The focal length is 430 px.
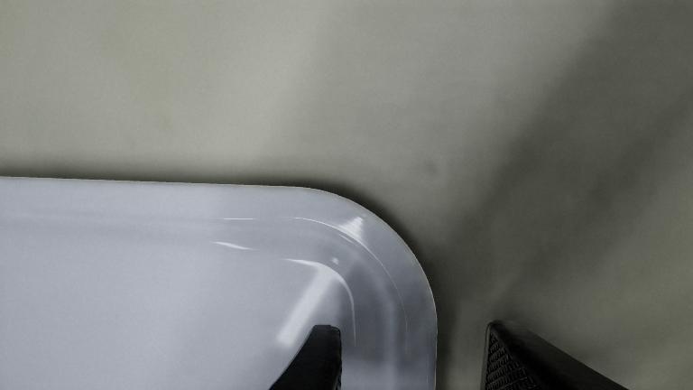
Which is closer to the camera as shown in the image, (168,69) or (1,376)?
(168,69)

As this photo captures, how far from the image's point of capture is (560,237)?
9.5 centimetres

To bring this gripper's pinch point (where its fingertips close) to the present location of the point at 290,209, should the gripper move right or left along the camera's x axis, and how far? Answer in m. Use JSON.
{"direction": "left", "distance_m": 0.027}

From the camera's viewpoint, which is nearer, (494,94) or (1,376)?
(494,94)

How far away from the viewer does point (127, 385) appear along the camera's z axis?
0.429ft

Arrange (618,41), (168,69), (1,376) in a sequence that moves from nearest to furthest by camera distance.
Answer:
(618,41), (168,69), (1,376)

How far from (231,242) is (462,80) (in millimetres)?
67

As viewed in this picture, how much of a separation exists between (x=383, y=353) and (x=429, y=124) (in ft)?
0.18

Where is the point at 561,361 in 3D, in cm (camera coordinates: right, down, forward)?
(3.7, 2.8, 7.4)

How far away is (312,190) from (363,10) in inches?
1.59

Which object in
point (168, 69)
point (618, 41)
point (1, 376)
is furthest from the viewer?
point (1, 376)

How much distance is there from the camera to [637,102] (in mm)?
86

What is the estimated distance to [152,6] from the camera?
4.13 inches

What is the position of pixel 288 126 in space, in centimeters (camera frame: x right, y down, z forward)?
(-1.4, -1.6, 10.4)

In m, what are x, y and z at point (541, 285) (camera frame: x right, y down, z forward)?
(0.044, 0.021, 0.098)

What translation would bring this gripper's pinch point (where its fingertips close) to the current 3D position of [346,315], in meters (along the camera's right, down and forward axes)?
(-0.015, -0.008, 0.010)

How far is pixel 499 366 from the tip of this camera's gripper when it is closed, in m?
0.02

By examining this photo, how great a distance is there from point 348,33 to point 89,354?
0.12 meters

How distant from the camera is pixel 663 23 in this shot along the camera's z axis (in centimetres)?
8.2

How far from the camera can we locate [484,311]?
0.10m

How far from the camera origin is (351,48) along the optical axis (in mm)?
96

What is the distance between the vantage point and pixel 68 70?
114 millimetres

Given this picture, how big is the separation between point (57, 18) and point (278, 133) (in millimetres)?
66

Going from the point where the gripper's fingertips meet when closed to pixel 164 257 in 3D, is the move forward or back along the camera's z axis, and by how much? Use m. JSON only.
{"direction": "forward", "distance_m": 0.019}

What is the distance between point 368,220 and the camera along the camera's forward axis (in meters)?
0.09

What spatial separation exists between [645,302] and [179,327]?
0.380 ft

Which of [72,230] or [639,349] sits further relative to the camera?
[72,230]
